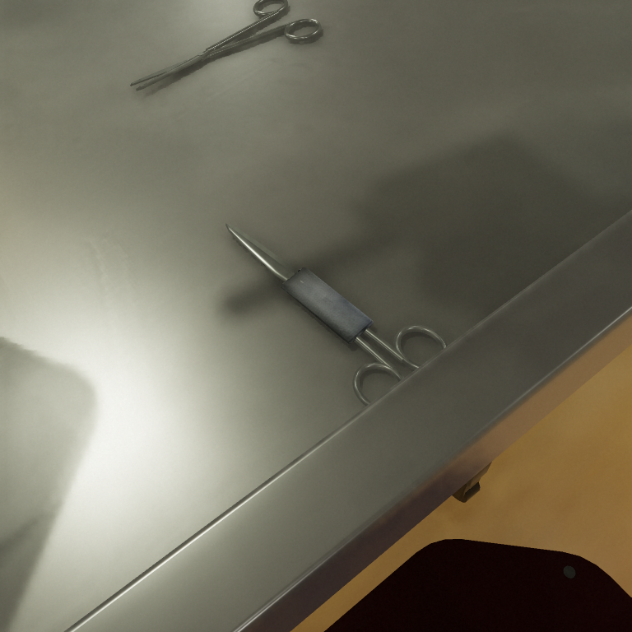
Operator: Taking the slender steel scissors located at (212, 53) as the closer one, how much farther is the spot at (601, 625)?
Robot: Approx. 18.5 cm.
Operator: quick check: the spot at (356, 392) or the spot at (391, 578) closer to cam?
Robot: The spot at (356, 392).
Operator: Do you think the spot at (491, 553) or the spot at (274, 31) is closer to the camera?
Robot: The spot at (274, 31).
Operator: From the camera, how far is the spot at (534, 616)?
Robot: Approx. 61.9 cm.
Operator: Tell me the distance from the viewpoint to the spot at (552, 616).
Robot: Approx. 61.8 cm.
